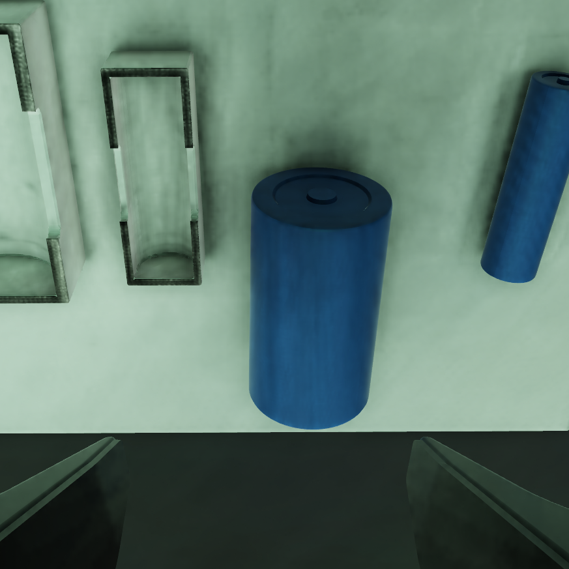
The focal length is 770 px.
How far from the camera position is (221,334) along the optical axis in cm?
21.8

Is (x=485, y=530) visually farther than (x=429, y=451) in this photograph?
No

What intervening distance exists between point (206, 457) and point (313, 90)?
0.129 meters

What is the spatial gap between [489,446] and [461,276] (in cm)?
7.2

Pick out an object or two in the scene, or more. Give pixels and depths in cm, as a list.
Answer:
- thin blue rod (544, 141): 17.4 cm
- thick blue cylinder (298, 283): 17.2 cm

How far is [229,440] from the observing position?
9.77 inches

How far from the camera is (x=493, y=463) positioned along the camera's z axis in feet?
0.838

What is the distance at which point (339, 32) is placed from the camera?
174 millimetres

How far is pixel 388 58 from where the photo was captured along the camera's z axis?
0.581 ft

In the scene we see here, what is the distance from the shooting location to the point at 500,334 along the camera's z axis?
219 millimetres

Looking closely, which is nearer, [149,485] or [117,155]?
[117,155]

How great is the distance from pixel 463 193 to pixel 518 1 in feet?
0.153

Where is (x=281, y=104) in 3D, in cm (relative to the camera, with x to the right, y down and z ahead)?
(-0.1, -4.2, 18.2)

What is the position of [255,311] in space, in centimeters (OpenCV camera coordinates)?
(-0.7, 0.6, 18.6)

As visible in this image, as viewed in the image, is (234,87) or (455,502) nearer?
(455,502)

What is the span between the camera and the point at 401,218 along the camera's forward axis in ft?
0.653

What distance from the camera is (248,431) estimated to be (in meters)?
0.238
